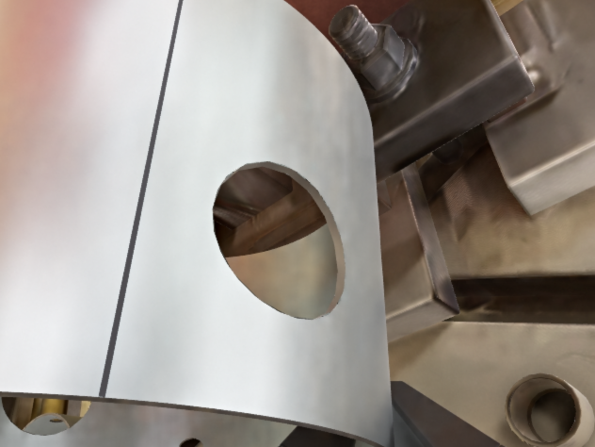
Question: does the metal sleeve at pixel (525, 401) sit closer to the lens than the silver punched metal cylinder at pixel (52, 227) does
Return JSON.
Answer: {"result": false}

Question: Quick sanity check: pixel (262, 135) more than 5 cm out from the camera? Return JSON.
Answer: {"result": true}

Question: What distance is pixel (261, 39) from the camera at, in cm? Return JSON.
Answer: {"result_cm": 8.4}

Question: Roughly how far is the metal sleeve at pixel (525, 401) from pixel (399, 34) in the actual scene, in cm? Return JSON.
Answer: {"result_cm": 16.6}

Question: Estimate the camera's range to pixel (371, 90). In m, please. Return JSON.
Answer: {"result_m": 0.223}

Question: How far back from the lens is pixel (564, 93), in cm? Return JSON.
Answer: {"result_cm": 20.9}

